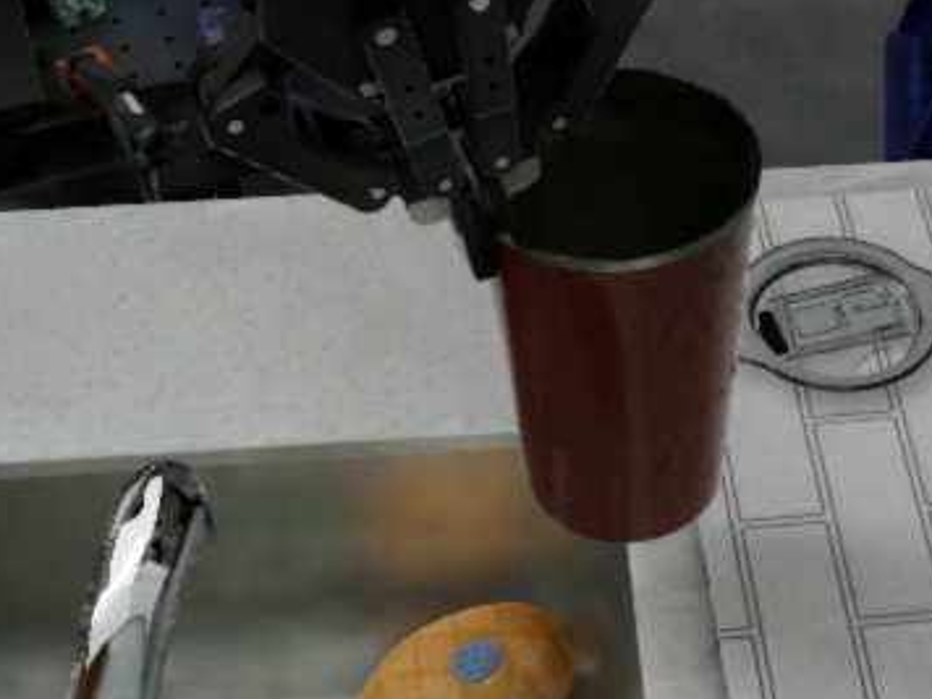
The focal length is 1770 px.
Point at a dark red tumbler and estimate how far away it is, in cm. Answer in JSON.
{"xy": [655, 341], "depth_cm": 52.6}
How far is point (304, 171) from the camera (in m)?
0.470
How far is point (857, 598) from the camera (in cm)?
66.5
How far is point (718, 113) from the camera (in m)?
0.543
